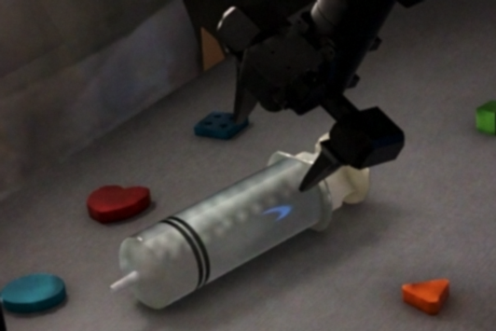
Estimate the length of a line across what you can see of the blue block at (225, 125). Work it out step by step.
Real span ≈ 5.1 cm
Edge pixels: (197, 122), (243, 128)
Span in pixels = √((243 - 197)² + (128 - 122)²) = 46 px
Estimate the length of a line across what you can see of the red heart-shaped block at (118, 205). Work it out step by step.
Real span ≈ 6.2 cm
Edge pixels: (86, 205), (150, 205)
Span in pixels = 150 - 86 = 64 px
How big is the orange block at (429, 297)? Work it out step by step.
Real span ≈ 3.9 cm
Edge pixels: (402, 300), (448, 296)
Span in pixels = √((448 - 402)² + (300 - 296)²) = 46 px
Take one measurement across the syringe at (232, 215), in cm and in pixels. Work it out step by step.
Real span ≈ 6.8 cm
Edge pixels: (220, 190), (253, 258)
Span in pixels = √((253 - 220)² + (258 - 190)²) = 76 px
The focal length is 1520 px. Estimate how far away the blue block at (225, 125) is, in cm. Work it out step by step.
Depth = focal length × real span / span in pixels = 1520 × 5.1 / 46 = 168.5 cm
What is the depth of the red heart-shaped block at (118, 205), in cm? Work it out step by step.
Depth = focal length × real span / span in pixels = 1520 × 6.2 / 64 = 147.2 cm
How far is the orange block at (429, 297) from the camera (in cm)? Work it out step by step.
Depth = focal length × real span / span in pixels = 1520 × 3.9 / 46 = 128.9 cm
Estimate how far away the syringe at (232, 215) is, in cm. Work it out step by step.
Depth = focal length × real span / span in pixels = 1520 × 6.8 / 76 = 136.0 cm
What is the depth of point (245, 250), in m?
1.349
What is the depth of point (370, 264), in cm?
136.4
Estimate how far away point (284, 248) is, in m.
1.407
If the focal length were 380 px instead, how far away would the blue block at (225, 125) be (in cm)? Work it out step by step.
Depth = focal length × real span / span in pixels = 380 × 5.1 / 46 = 42.1 cm
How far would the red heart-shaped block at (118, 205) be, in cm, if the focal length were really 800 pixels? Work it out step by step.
Depth = focal length × real span / span in pixels = 800 × 6.2 / 64 = 77.5 cm
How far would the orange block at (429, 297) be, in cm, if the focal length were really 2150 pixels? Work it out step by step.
Depth = focal length × real span / span in pixels = 2150 × 3.9 / 46 = 182.3 cm
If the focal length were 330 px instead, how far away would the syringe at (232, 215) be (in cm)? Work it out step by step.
Depth = focal length × real span / span in pixels = 330 × 6.8 / 76 = 29.5 cm
